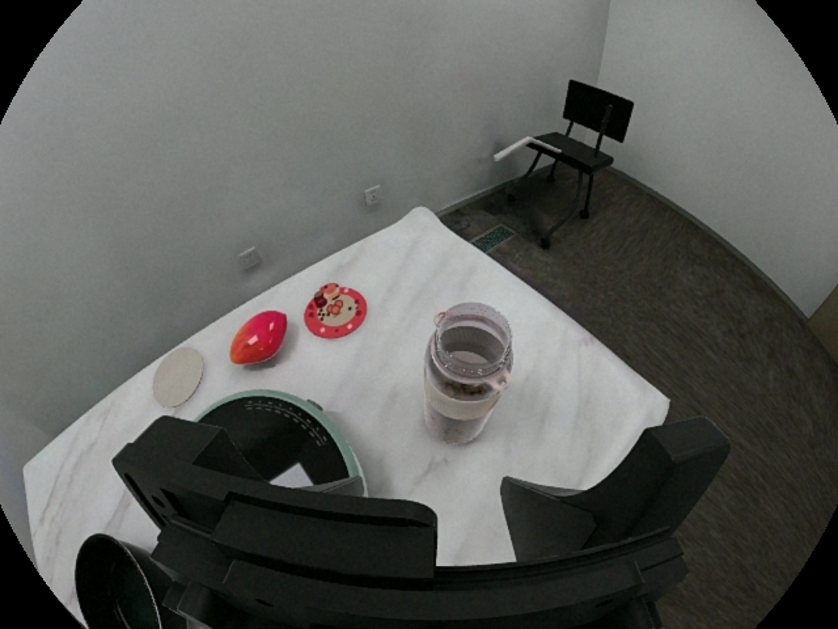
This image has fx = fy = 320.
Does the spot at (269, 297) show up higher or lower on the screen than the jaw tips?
The spot at (269, 297) is higher in the photo.
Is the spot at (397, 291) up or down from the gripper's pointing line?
For pointing at the spot at (397, 291), the required vertical shift in the end effector's frame is down.
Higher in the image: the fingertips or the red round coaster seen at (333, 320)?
The red round coaster seen at (333, 320) is higher in the image.
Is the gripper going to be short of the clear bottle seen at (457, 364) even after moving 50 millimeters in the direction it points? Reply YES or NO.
YES
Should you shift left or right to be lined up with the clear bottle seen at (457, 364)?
Should be right.
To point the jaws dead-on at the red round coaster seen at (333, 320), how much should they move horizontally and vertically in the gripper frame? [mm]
It's 162 millimeters left and 55 millimeters down in the gripper's frame.
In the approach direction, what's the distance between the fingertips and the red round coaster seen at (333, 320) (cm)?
About 36.6 centimeters along the axis.
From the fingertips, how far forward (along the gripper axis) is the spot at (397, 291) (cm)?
Estimated 42.7 centimeters.
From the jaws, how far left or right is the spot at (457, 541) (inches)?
Close to 1.4 inches right.
